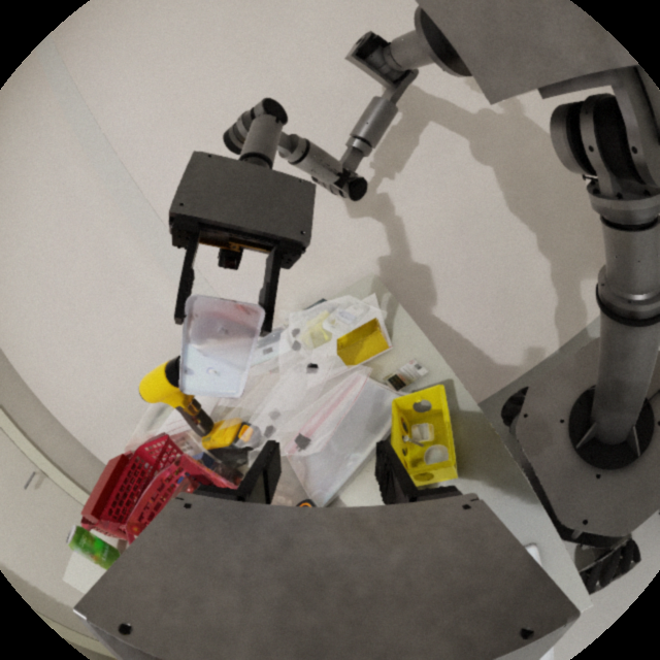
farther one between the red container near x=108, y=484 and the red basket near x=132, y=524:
the red container
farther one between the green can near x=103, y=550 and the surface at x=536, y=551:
the green can near x=103, y=550
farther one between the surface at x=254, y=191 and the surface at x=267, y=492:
the surface at x=254, y=191
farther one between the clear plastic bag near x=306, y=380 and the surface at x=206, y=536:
the clear plastic bag near x=306, y=380
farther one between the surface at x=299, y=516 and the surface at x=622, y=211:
the surface at x=622, y=211
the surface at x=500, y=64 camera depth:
18.6 cm
